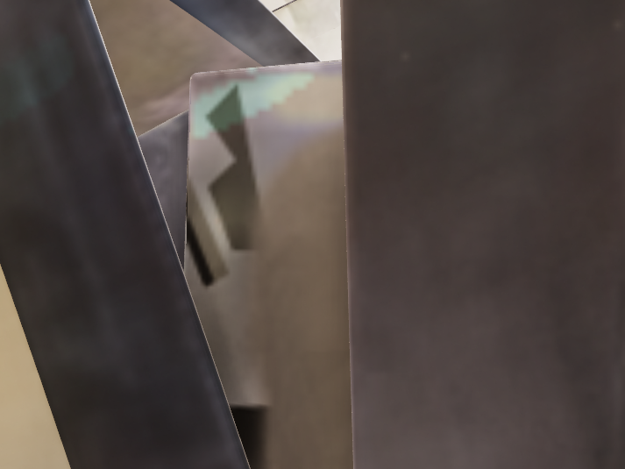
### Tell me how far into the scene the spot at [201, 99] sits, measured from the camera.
It's about 12.9cm away.

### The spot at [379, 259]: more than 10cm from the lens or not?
no

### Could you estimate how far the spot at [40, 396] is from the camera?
Close to 10.0cm.

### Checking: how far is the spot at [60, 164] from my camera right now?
9.7cm.

